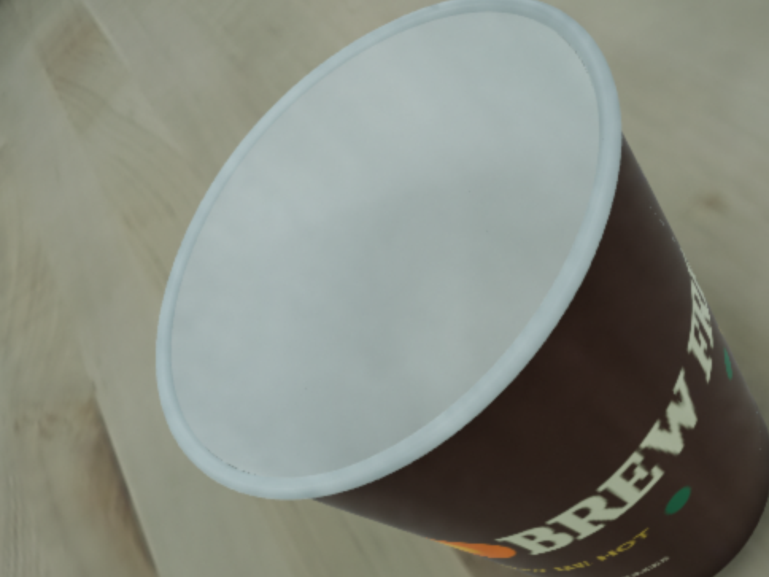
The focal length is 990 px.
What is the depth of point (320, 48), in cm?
40.6
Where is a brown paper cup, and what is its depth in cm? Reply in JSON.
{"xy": [428, 196], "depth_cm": 20.3}
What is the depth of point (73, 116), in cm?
52.9
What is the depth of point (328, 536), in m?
0.276
